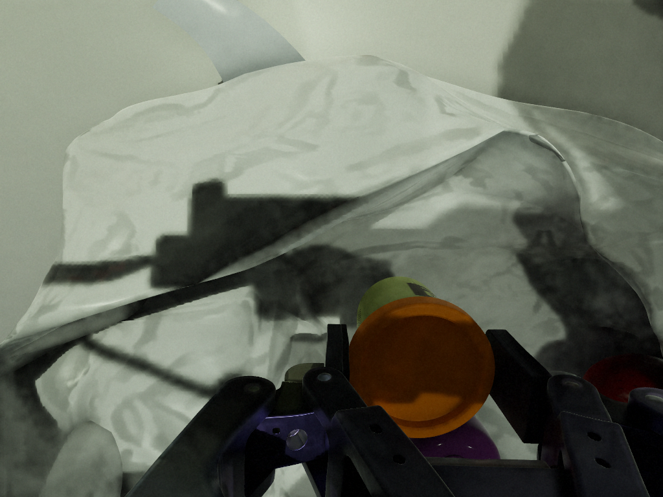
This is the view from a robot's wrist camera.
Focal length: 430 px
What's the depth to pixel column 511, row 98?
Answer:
20.6 cm
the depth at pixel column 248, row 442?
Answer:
10.7 cm
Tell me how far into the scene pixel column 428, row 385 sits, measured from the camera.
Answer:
15.2 cm
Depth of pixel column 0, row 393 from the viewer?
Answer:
15.0 cm
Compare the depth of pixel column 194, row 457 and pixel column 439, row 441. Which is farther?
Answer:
pixel column 439, row 441
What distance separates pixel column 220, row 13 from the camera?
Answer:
14.0 cm
